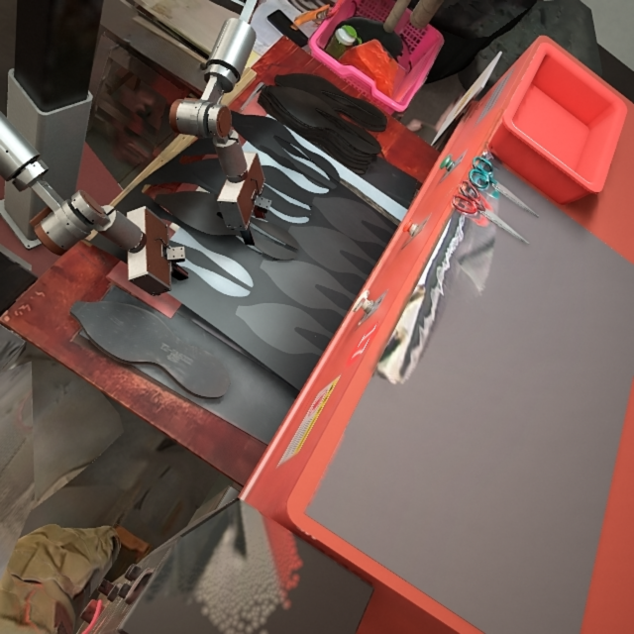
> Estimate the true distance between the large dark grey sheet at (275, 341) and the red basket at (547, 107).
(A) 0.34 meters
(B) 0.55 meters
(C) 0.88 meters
C
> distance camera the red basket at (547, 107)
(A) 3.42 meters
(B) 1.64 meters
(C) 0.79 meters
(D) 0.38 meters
B
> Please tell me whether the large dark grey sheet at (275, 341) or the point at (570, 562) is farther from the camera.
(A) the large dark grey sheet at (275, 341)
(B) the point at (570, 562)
A
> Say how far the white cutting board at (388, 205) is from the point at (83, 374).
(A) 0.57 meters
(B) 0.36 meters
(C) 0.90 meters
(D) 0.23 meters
C
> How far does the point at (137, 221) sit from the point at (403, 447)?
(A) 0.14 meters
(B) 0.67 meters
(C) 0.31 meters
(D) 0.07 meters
B
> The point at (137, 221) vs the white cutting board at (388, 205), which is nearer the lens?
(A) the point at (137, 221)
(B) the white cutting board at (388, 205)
A
